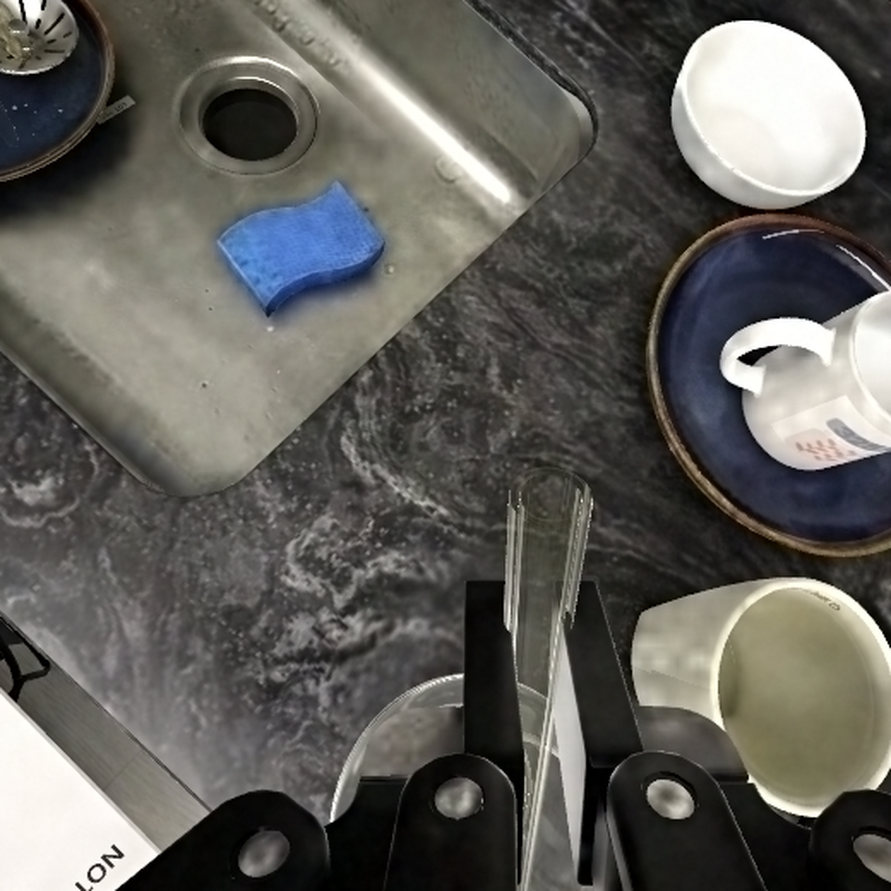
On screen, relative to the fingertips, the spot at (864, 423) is higher.
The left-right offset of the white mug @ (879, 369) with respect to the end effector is 23.8 cm to the right.
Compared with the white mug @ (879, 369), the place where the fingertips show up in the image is lower.
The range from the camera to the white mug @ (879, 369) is 40.4 cm.
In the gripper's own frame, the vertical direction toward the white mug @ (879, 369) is down.
